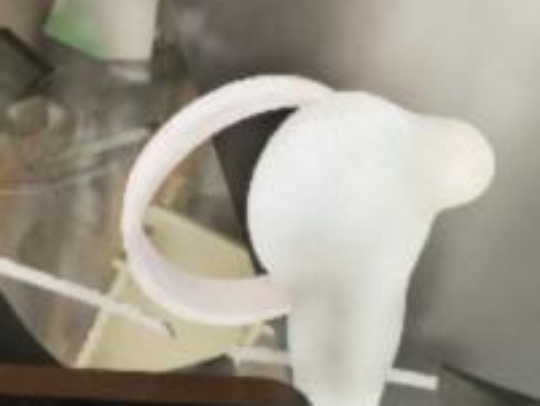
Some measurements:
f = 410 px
Question: Which lies at a shorter distance from the camera: the spot at pixel column 55, row 33 or the hand controller near column 364, row 173?
Answer: hand controller near column 364, row 173

Question: How far back from the lens is the spot at pixel column 213, row 294 (mm)? Leave out the unit.
Answer: 139

Question: The spot at pixel column 441, row 25 — depth (mm)? Leave out the unit.
Answer: 111

Question: Where along the depth axis is the spot at pixel column 321, row 372, counting from the camera (mm)? Leave out the unit.
Answer: 126

Question: Range to the spot at pixel column 202, row 82 (mm)? Leave out the unit.
Answer: 133

